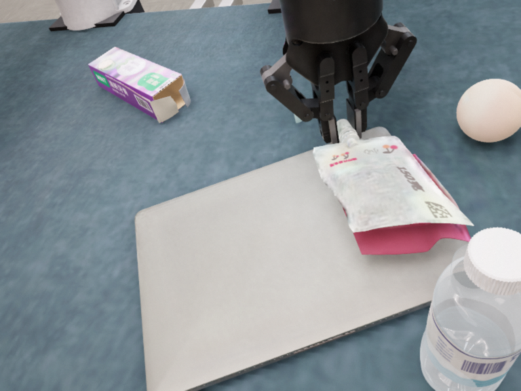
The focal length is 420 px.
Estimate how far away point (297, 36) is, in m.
0.310
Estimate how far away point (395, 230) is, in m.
0.333
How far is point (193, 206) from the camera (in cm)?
46.5
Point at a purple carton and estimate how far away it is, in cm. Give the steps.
Position in the image: (158, 85)
Edge pixels: (127, 103), (152, 62)
Size in the image = √((152 − 127)² + (103 − 62)²) = 48 px
Real size ≈ 7.4 cm
Depth = focal length × real size / size in the image = 420 × 7.4 / 48 = 64.8 cm
